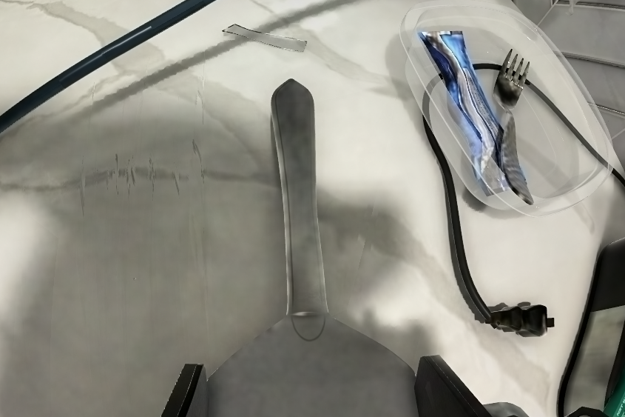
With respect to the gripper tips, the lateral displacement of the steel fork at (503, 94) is 17 cm to the right.
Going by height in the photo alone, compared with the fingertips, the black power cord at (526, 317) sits higher.
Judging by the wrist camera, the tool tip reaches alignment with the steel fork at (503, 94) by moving up.
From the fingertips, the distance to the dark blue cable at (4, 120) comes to 19 cm.
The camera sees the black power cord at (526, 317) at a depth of 17 cm.
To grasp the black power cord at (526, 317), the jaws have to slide right.
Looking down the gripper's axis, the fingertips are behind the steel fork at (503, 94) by 15 cm.
